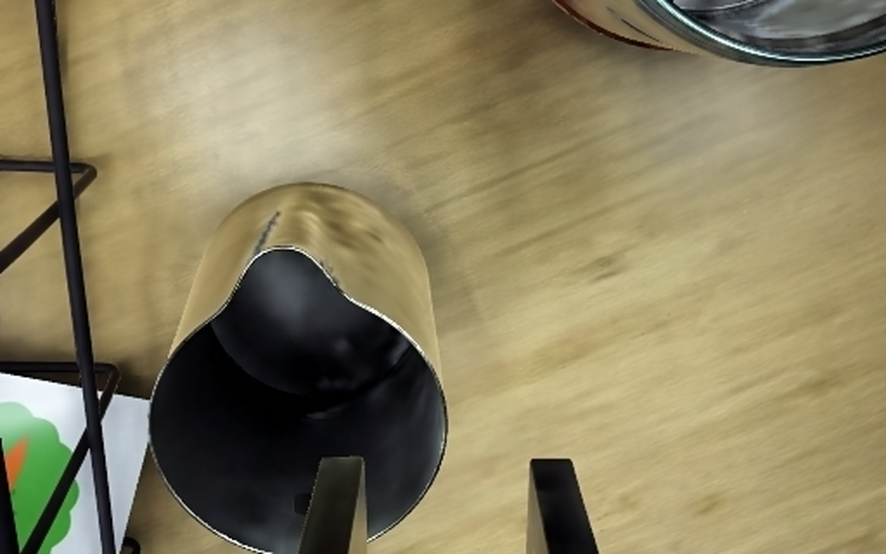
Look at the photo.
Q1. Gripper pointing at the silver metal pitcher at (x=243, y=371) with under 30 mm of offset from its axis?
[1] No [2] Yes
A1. 1

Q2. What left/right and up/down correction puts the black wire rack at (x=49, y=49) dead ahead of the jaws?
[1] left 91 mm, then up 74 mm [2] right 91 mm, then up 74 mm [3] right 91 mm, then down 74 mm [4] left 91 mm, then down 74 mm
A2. 1

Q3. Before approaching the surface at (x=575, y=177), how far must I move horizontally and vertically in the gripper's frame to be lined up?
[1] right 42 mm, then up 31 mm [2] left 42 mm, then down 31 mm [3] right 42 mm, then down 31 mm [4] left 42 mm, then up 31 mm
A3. 1

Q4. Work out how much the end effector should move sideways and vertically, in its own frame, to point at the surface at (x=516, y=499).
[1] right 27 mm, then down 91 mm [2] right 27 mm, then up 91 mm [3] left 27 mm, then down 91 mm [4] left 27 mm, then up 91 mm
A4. 1

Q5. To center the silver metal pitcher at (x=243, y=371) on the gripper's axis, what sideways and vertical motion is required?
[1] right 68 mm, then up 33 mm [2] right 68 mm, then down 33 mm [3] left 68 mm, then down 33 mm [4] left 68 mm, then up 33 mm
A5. 3

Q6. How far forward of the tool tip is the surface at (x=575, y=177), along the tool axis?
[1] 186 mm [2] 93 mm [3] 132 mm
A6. 3

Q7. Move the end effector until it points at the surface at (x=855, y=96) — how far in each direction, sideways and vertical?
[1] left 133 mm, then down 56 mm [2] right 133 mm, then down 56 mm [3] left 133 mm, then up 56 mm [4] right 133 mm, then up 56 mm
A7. 4

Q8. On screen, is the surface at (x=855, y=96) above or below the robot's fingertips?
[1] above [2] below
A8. 1

